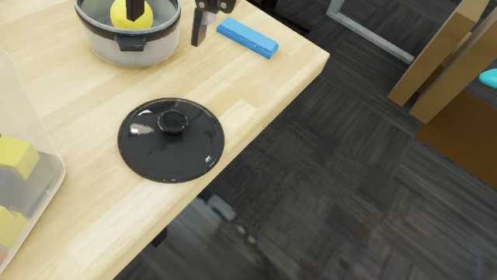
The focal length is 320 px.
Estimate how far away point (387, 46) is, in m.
1.917
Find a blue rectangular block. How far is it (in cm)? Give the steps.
Pixel: (230, 32)
Edges: (220, 23), (275, 52)
Size in pixels = √((275 - 220)² + (52 - 23)²) = 62 px
Actual size ≈ 9.6 cm
Depth = focal length · actual size / size in pixels = 320 · 9.6 / 62 = 49.5 cm
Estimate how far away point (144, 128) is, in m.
0.350
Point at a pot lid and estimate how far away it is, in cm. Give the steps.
Pixel: (160, 132)
Edges: (117, 140), (225, 140)
Size in pixels = 225 - 117 = 108 px
Actual size ≈ 11.8 cm
Depth = focal length · actual size / size in pixels = 320 · 11.8 / 108 = 35.0 cm
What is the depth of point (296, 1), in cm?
206.8
